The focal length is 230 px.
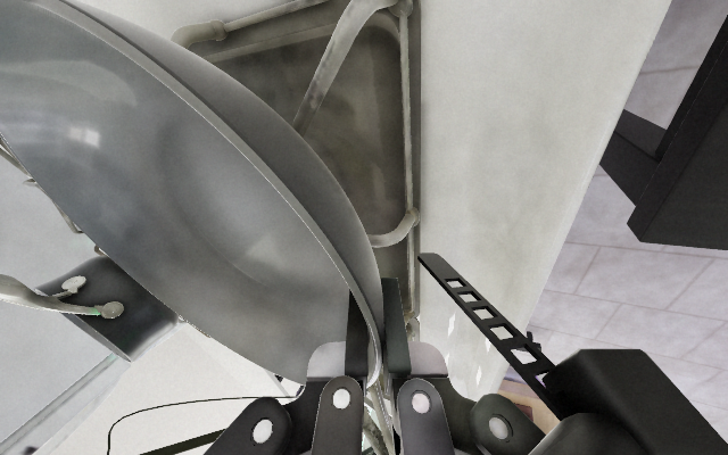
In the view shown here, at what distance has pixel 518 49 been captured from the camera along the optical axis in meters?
0.087

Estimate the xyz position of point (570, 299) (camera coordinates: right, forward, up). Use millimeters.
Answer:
(1012, 1151, -354)

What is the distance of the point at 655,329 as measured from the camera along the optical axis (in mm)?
1065

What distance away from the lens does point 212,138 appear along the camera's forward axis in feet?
0.372

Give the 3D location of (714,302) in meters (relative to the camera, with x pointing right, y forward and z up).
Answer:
(1.359, 0.909, -0.289)

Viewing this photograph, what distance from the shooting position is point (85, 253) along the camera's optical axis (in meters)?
0.510

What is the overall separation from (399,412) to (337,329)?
0.335ft

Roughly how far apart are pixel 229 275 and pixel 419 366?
0.597 feet

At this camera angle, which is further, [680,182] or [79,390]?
[79,390]

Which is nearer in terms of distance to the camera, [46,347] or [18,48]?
[18,48]

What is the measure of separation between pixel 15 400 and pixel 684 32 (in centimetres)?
170.2

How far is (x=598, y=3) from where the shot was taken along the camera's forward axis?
0.070m

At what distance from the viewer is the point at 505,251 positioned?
130 millimetres

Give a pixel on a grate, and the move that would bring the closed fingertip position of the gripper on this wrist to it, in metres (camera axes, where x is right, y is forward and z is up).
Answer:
(361, 11), offset (-0.005, -0.030, 0.097)

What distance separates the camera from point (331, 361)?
0.243ft

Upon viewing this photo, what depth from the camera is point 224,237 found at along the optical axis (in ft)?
0.556

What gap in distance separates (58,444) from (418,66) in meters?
0.992

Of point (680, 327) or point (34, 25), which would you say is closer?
point (34, 25)
